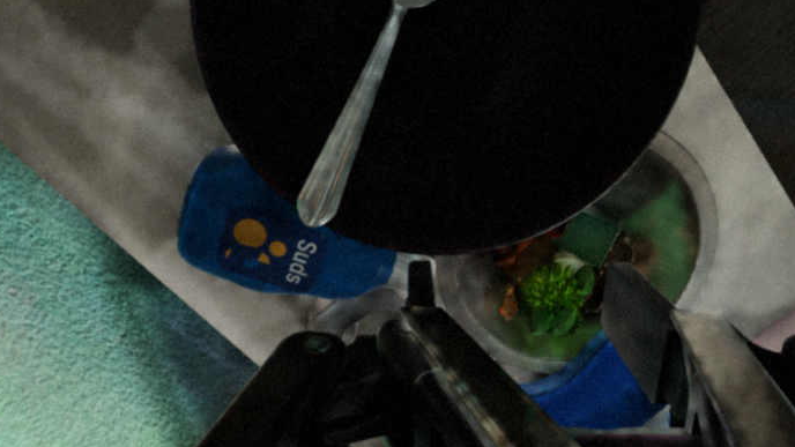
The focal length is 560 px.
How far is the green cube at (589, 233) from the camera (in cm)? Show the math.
Actual size ≈ 3.0 cm
Edge pixels: (568, 223), (612, 245)
Size in the image = √((612 − 568)² + (245 − 223)²) = 49 px
Distance = focal length × actual size ÷ size in the image = 560 × 3.0 ÷ 49 = 34.3 cm
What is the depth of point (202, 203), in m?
0.258
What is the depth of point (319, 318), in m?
0.309
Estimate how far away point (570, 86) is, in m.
0.246
